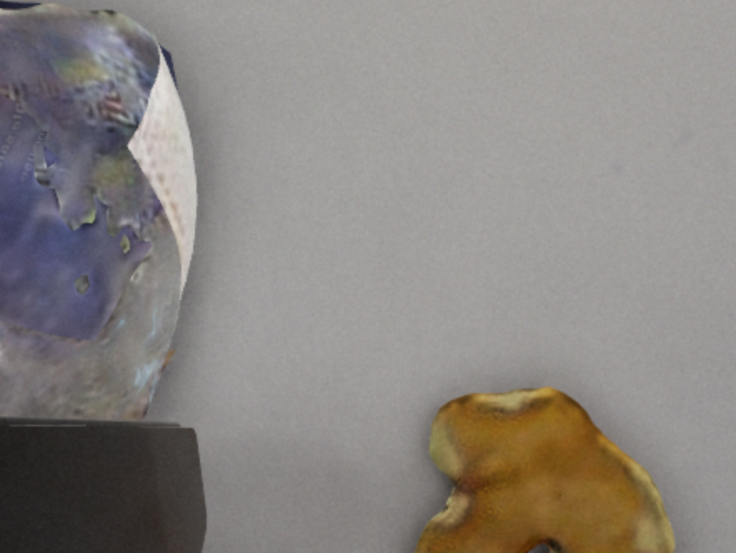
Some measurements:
My fingers vs the point at (628, 205): how far apart, left to right?
Right by 0.026 m
0.065 m forward along the gripper axis — would that still leave it short of the point at (217, 57)? True or false?
True
Given the gripper's current pointing direction, how far ahead of the fingertips is the point at (628, 205)?
0.093 m
For the next grasp on the point at (217, 57), shift left or shift right?
Left
